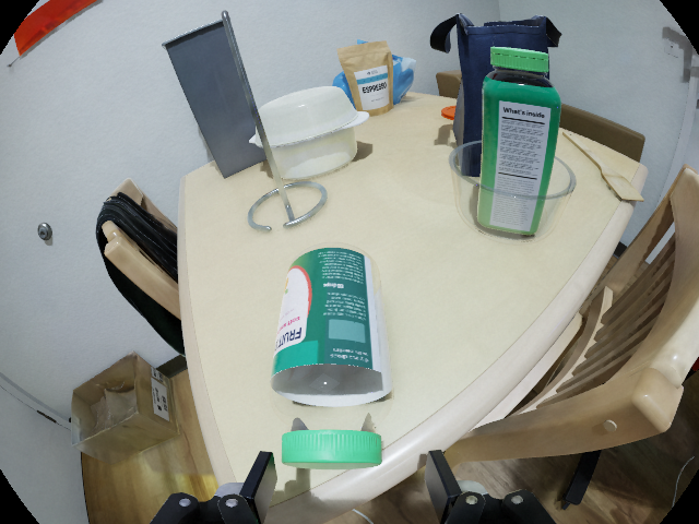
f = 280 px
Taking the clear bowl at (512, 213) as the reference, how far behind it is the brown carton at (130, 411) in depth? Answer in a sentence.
Depth difference is 575 mm.
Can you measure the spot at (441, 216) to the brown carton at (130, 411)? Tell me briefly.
Roughly 1335 mm.
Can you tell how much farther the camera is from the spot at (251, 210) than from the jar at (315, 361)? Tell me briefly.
Roughly 289 mm.
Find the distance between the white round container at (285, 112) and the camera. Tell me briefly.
Around 400 mm.
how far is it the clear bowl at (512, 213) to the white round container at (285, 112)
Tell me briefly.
Roughly 364 mm in a straight line.
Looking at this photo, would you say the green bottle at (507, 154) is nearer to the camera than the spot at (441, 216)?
yes
